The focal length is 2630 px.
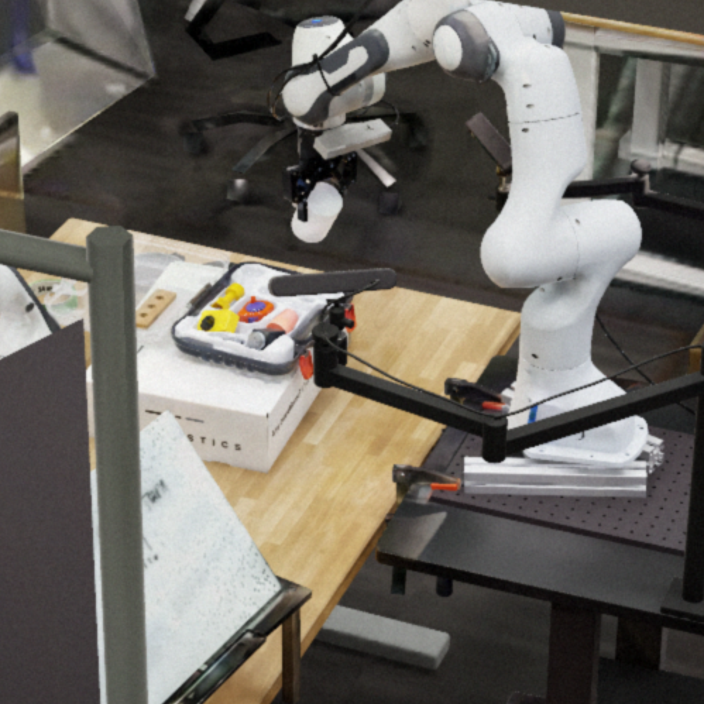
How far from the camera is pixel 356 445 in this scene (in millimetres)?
4366

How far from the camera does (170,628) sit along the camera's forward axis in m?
3.522

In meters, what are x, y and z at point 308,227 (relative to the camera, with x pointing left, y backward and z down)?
(0.075, -4.482, -0.212)

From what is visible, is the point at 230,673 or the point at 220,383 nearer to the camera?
the point at 230,673

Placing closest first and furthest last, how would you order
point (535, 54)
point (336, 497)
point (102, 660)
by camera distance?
point (102, 660) < point (535, 54) < point (336, 497)

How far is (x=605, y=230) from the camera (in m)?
3.941

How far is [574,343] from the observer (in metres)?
4.011

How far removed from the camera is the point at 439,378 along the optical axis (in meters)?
4.545

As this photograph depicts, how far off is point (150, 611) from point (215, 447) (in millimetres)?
815

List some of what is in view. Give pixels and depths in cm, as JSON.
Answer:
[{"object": "white mug", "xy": [318, 201], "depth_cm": 446.3}, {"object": "brown wooden block", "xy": [148, 311], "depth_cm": 448.1}, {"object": "yellow toy", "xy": [208, 325], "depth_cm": 437.2}]

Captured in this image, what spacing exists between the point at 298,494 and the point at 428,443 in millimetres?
262

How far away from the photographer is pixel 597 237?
12.908 feet

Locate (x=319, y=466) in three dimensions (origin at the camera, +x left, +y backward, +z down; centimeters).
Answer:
(5.3, -431.1, 18.7)

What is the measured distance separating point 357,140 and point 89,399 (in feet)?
2.020

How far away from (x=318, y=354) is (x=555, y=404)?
568 mm

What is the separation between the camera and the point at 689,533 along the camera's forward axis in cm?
381.2

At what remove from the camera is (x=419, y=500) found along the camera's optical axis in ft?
13.478
